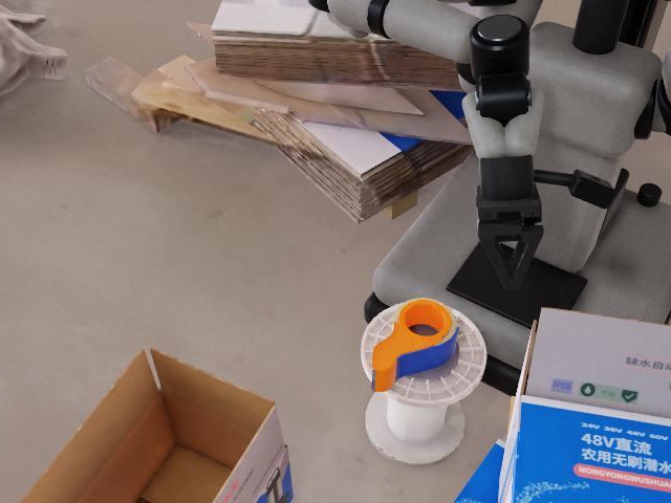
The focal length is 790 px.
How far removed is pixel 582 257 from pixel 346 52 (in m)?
0.600

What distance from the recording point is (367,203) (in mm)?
1619

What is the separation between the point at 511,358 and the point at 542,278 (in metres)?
0.156

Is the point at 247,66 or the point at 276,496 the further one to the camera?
the point at 247,66

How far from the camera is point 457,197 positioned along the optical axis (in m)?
1.522

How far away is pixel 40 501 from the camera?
3.412 ft

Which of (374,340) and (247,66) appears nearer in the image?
(374,340)

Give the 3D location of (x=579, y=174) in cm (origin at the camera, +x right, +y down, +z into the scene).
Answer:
(25.8, -8.2, 84.1)

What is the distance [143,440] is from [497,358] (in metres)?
0.608

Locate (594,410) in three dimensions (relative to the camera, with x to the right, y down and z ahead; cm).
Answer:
(29.6, 18.1, 90.7)

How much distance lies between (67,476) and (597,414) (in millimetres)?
699

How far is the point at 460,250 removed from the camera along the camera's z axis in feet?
4.685

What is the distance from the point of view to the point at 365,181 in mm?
1579

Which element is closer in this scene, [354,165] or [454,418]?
[454,418]

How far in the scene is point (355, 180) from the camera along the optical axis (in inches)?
61.71

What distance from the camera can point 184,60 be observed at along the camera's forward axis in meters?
2.092

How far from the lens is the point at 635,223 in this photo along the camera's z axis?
1469 mm
